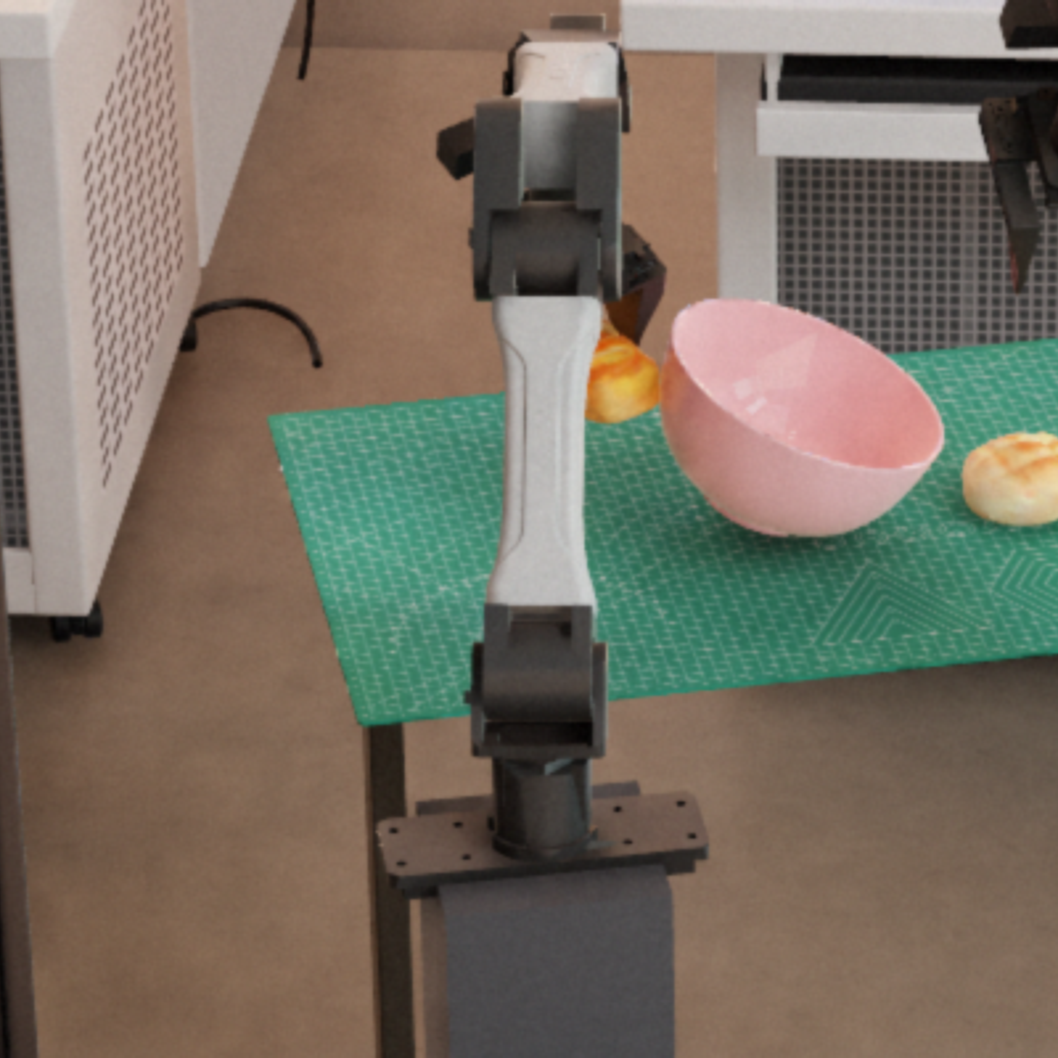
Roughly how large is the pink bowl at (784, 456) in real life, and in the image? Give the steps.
Real size ~ 18.6 cm
Opposite edges: (664, 363), (912, 487)
Apparent size = sqrt((912 - 664)**2 + (487 - 363)**2) = 277 px
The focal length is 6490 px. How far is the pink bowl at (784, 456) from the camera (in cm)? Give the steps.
Distance from the camera = focal length * real size / apparent size = 6490 * 18.6 / 277 = 435.8 cm
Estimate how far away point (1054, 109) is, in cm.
427.8
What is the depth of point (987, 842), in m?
5.477
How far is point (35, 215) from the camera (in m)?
5.580
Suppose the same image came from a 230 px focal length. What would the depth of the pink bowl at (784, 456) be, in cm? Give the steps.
Distance from the camera = focal length * real size / apparent size = 230 * 18.6 / 277 = 15.4 cm
